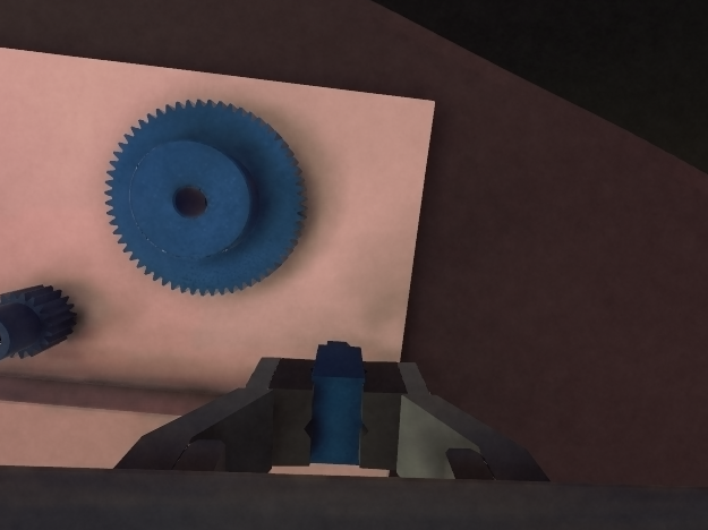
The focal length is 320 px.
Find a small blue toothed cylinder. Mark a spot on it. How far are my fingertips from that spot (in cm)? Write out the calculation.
Where the fingertips would meet: pixel (338, 383), depth ≈ 8.8 cm
Small blue toothed cylinder: pixel (3, 335), depth ≈ 9.4 cm
Ahead = object depth - fingertip depth = 9.4 - 8.8 = 0.6 cm
Right of the fingertips ≈ -9.7 cm
Down from the fingertips ≈ -1.1 cm
Distance = √(ahead² + right² + down²) = √(0.6² + (-9.7)² + (-1.1)²) = 9.8 cm
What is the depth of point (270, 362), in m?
0.079
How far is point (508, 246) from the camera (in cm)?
12.2
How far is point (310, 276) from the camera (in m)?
0.115
